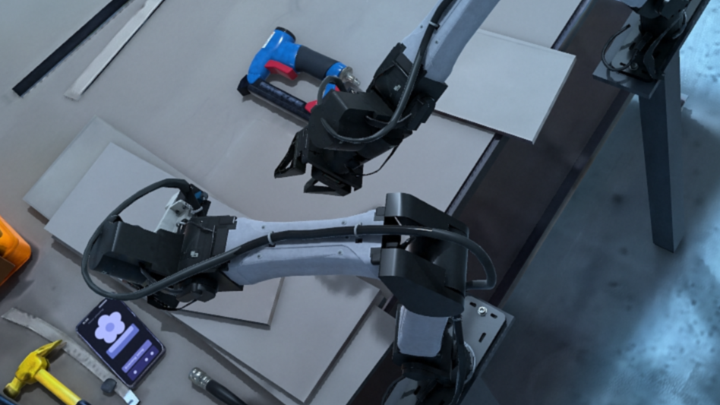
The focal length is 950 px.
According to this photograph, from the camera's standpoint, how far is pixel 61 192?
1.702 metres

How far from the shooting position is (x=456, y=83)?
1.560 m

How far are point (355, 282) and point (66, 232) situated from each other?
547mm

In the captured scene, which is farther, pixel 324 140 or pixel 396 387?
pixel 396 387

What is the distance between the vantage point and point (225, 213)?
1.557 m

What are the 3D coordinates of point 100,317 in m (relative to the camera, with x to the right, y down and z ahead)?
(-0.430, 0.190, 1.577)

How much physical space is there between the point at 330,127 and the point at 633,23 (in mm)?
592

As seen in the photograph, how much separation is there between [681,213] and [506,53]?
0.717 m

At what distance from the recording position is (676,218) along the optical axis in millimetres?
2026

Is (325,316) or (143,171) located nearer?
(325,316)

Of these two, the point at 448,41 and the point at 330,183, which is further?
the point at 330,183

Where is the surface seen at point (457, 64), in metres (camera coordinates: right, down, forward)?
(0.161, -0.229, 1.576)

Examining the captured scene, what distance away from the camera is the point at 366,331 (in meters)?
1.401

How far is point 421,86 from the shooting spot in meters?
1.192

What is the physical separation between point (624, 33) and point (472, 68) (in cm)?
24.4

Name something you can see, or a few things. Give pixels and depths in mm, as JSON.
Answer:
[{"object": "light grey strip", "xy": [97, 70], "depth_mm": 1840}, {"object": "black smartphone", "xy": [118, 344], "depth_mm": 1542}, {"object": "light grey panel", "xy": [308, 310], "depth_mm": 1431}, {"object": "long thin black strip", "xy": [108, 12], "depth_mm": 1900}, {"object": "pneumatic stapler", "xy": [260, 68], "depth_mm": 1680}]

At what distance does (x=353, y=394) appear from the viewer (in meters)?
1.364

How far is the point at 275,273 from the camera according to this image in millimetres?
1010
